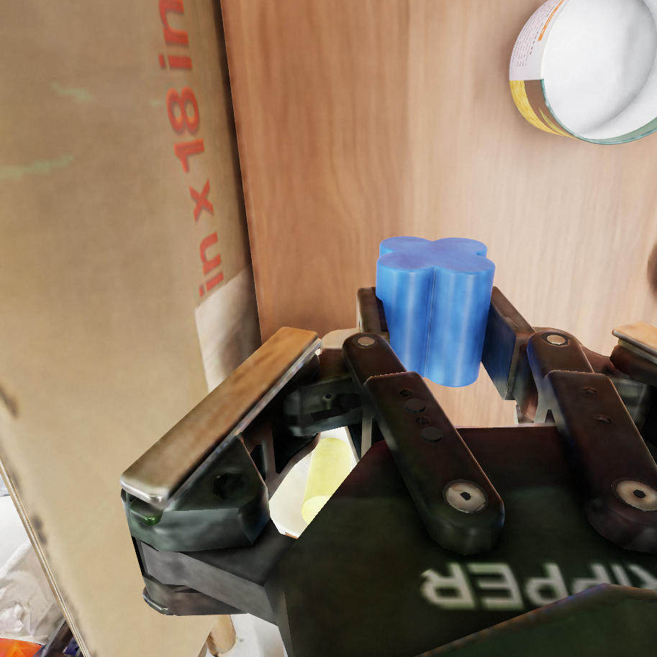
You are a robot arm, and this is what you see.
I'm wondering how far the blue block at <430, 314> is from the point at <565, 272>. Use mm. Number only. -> 173
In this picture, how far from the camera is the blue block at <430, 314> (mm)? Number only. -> 155
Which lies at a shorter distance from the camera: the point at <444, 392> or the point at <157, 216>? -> point at <157, 216>
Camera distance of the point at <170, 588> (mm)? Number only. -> 84
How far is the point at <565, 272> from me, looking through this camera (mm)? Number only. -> 289
